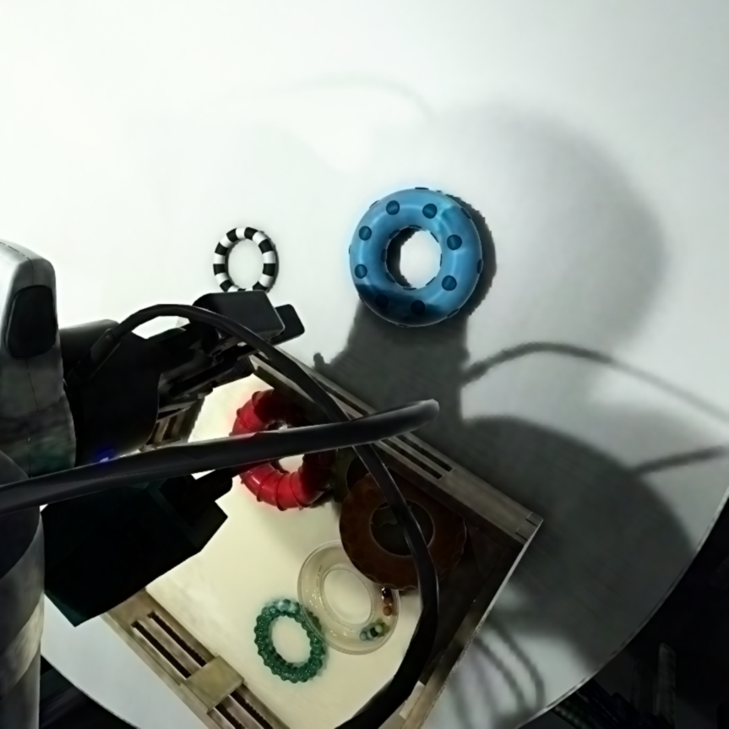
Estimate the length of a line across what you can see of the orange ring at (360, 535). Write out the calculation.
Actual size ~ 7.6 cm
Edge pixels: (349, 490), (394, 589)
Size in pixels = sqrt((394 - 349)**2 + (589 - 490)**2) = 109 px
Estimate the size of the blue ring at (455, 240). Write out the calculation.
Actual size ~ 9.6 cm
Edge pixels: (384, 319), (446, 196)
Size in pixels = sqrt((446 - 384)**2 + (319 - 196)**2) = 138 px
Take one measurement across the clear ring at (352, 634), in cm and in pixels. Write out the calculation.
Actual size ~ 8.3 cm
Edge pixels: (301, 564), (388, 640)
Size in pixels = sqrt((388 - 301)**2 + (640 - 564)**2) = 116 px
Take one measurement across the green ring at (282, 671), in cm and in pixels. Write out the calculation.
Actual size ~ 6.3 cm
Edge pixels: (263, 608), (310, 677)
Size in pixels = sqrt((310 - 263)**2 + (677 - 608)**2) = 83 px
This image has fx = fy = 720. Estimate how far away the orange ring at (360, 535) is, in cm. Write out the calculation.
Distance from the camera = focal length * actual size / size in pixels = 720 * 7.6 / 109 = 50.2 cm
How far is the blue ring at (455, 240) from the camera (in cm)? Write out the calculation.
Distance from the camera = focal length * actual size / size in pixels = 720 * 9.6 / 138 = 50.1 cm
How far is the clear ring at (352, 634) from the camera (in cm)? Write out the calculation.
Distance from the camera = focal length * actual size / size in pixels = 720 * 8.3 / 116 = 51.5 cm
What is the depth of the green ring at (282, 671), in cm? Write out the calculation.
Distance from the camera = focal length * actual size / size in pixels = 720 * 6.3 / 83 = 54.7 cm
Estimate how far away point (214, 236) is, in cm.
62.2
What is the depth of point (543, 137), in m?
0.48
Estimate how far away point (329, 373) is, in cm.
56.8
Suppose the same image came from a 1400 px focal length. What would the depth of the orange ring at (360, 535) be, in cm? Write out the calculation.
Distance from the camera = focal length * actual size / size in pixels = 1400 * 7.6 / 109 = 97.6 cm
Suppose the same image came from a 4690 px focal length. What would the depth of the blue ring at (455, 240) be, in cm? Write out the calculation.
Distance from the camera = focal length * actual size / size in pixels = 4690 * 9.6 / 138 = 326.3 cm
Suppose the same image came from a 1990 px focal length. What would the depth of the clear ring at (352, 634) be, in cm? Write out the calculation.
Distance from the camera = focal length * actual size / size in pixels = 1990 * 8.3 / 116 = 142.4 cm
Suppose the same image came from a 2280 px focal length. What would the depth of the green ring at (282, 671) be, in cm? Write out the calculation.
Distance from the camera = focal length * actual size / size in pixels = 2280 * 6.3 / 83 = 173.1 cm
